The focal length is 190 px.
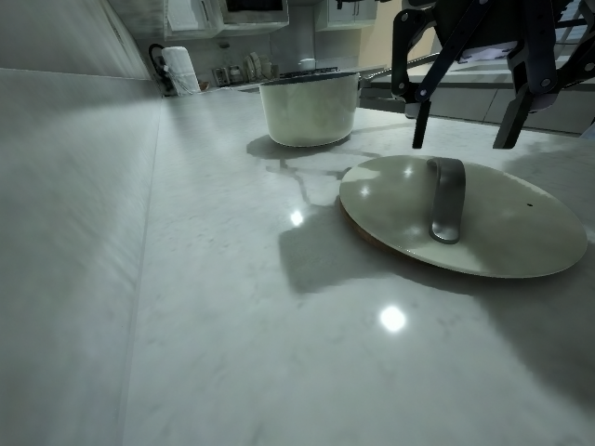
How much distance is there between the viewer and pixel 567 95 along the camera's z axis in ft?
2.826

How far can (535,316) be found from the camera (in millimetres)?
120

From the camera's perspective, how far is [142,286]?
0.548ft

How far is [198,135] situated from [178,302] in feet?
1.884

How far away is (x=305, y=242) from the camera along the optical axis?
7.46 inches

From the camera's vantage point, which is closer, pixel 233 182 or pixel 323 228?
pixel 323 228

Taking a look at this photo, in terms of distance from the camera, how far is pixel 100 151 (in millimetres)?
205

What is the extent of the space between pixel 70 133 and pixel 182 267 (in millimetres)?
148

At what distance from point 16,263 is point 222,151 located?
393 mm

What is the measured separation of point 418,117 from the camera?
0.176 metres

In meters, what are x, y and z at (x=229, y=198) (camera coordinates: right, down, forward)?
(-0.096, -0.034, 0.270)

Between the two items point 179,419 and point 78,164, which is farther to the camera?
point 78,164

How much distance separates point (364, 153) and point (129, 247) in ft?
1.165

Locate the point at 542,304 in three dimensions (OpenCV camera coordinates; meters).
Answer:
(0.159, 0.053, 0.125)

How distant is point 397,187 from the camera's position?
21.2 centimetres

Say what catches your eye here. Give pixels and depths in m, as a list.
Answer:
- cream pot [295,102]: 0.334 m
- cream lid [535,242]: 0.144 m

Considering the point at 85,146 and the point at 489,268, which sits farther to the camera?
the point at 85,146

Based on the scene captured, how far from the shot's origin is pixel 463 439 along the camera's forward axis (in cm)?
8.5
